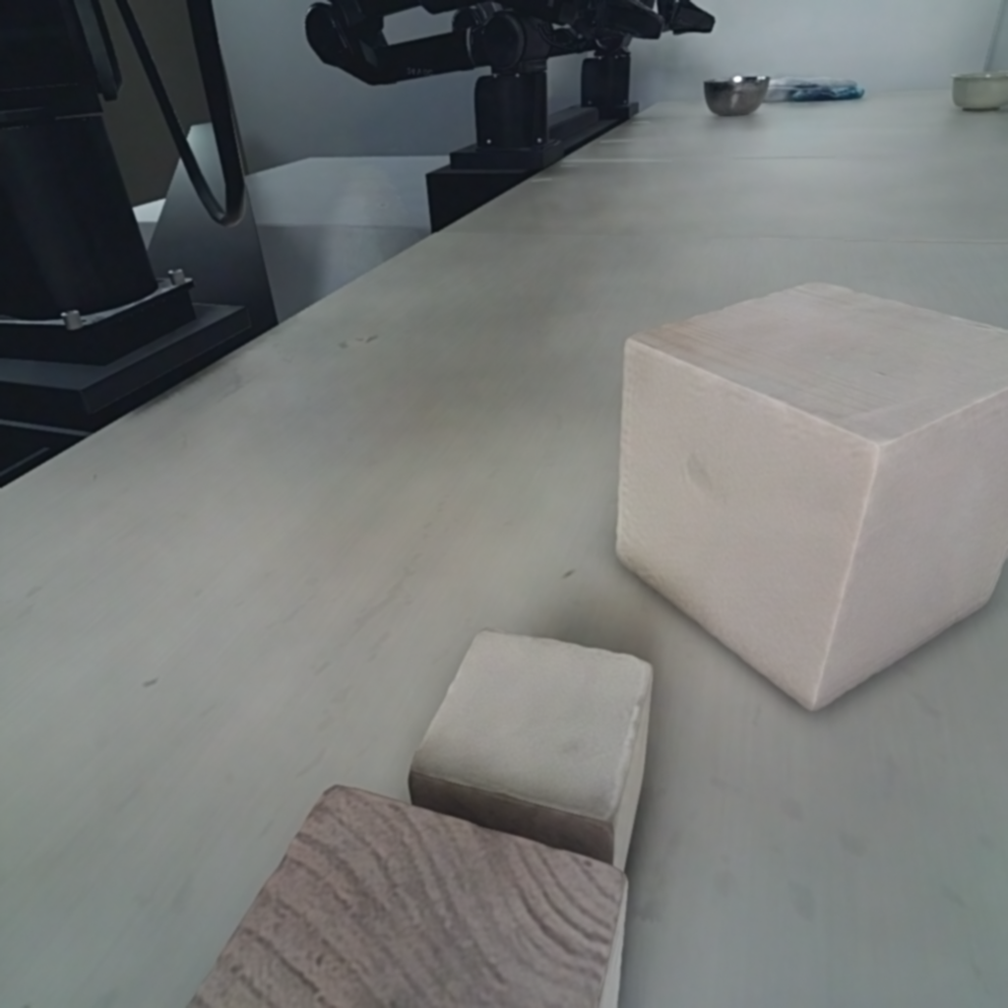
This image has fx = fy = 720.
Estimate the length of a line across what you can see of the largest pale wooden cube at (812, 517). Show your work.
Physical size ≈ 12.6 cm
Endpoints: (812, 282), (812, 710)
Size in the image = 710 − 282 = 428 px
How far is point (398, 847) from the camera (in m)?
0.108
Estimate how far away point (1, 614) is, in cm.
23.9
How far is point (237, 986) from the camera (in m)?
0.093
